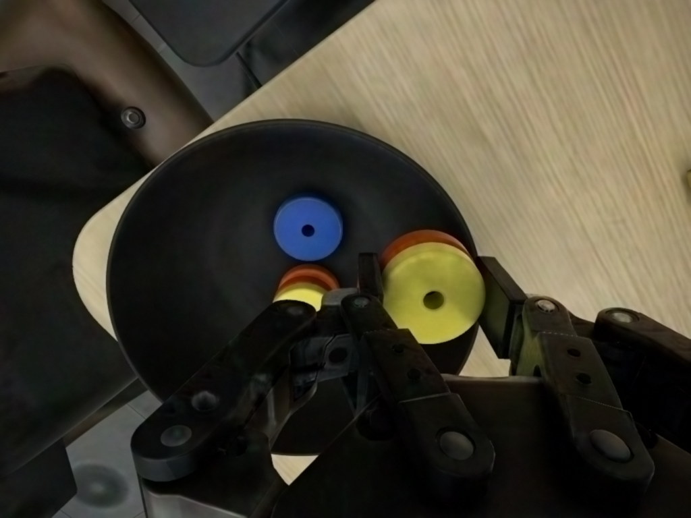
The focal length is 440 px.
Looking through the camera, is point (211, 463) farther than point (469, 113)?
No

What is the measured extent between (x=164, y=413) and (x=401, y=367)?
46mm

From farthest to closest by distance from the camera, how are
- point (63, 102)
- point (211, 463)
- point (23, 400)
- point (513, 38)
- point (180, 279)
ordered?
point (63, 102) → point (23, 400) → point (180, 279) → point (513, 38) → point (211, 463)

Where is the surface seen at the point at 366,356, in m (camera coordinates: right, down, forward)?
(0.005, 0.022, 0.100)

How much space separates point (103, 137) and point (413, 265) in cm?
44.1

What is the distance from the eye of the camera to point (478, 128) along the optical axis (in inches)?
9.28

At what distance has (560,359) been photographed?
3.73 inches

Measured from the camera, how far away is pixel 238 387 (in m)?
0.089

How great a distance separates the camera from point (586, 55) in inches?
8.79

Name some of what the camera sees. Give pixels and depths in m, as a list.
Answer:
- blue disc (312, 203): 0.233 m
- orange disc (314, 272): 0.250 m

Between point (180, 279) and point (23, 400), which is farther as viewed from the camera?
point (23, 400)

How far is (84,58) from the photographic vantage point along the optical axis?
1.487ft

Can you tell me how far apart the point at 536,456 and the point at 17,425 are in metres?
0.486

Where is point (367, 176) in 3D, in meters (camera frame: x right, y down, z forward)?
(0.012, -0.044, 0.231)

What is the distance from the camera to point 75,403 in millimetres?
434

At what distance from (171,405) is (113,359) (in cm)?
42.4

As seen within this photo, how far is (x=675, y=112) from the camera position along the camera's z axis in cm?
23.4

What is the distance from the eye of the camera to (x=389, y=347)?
9.7 cm
